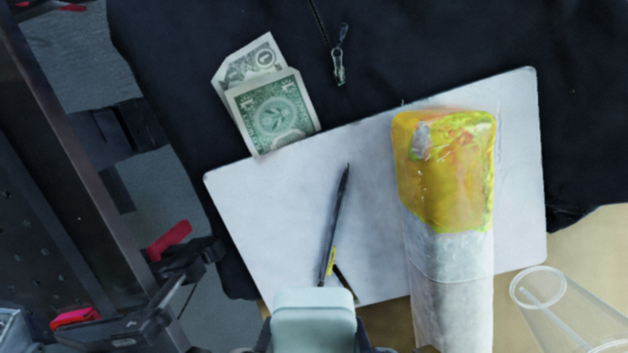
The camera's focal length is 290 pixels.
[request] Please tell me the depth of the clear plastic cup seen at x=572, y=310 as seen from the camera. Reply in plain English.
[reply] The depth of the clear plastic cup seen at x=572, y=310 is 25.5 cm.
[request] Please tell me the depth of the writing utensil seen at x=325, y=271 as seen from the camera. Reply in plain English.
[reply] The depth of the writing utensil seen at x=325, y=271 is 29.9 cm.
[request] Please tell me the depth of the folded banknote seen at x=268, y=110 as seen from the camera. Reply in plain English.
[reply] The depth of the folded banknote seen at x=268, y=110 is 25.2 cm.
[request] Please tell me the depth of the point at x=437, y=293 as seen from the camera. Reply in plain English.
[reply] The depth of the point at x=437, y=293 is 23.7 cm.
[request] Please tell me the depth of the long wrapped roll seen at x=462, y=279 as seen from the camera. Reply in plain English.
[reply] The depth of the long wrapped roll seen at x=462, y=279 is 22.9 cm.
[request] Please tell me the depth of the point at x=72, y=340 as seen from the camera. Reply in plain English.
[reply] The depth of the point at x=72, y=340 is 22.3 cm.
